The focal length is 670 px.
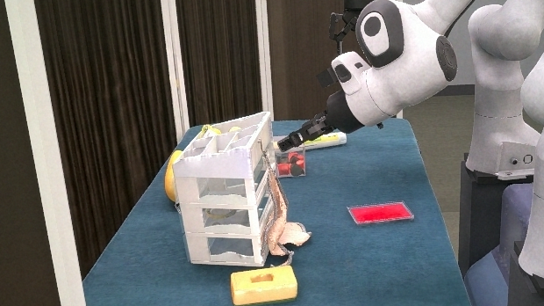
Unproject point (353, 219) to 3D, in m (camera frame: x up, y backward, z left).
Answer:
(-0.142, -1.430, -0.174)

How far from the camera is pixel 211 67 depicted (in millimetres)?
2274

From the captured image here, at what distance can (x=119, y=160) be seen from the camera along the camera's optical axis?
80.77 inches

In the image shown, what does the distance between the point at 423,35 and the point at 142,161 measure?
1272 mm

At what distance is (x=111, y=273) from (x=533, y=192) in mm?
787

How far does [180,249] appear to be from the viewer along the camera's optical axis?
1.360m

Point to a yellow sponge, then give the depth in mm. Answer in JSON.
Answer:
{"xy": [272, 280], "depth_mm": 1165}

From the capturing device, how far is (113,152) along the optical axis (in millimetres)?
2034

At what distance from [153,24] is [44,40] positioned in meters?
0.345

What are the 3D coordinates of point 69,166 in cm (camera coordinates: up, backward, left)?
(-4.0, -195.0, 59.1)

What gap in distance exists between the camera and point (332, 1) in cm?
247.4

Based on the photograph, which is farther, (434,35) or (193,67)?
(193,67)

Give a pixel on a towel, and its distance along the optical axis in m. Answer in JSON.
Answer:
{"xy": [289, 229], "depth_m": 1.356}

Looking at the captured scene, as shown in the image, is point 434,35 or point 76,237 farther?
point 76,237

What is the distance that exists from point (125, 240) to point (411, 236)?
59.3 cm

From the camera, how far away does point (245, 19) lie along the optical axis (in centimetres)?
240.4

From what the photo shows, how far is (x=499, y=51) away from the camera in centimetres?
145.6

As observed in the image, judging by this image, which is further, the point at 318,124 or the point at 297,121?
the point at 297,121

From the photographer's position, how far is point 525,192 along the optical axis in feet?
4.754
